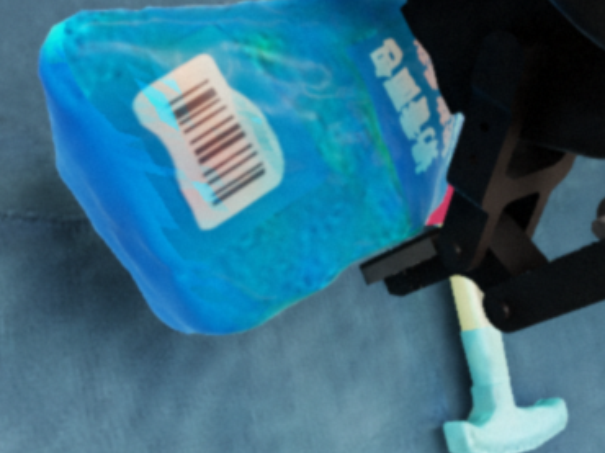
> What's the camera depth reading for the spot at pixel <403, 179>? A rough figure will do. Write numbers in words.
Twenty-three centimetres.
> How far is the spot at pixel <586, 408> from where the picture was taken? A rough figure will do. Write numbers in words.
Forty-six centimetres.
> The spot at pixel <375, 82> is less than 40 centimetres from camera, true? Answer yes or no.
Yes.
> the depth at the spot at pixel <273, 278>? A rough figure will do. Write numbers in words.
Twenty-two centimetres.
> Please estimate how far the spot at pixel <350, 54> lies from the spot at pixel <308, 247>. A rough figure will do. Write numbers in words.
Five centimetres.
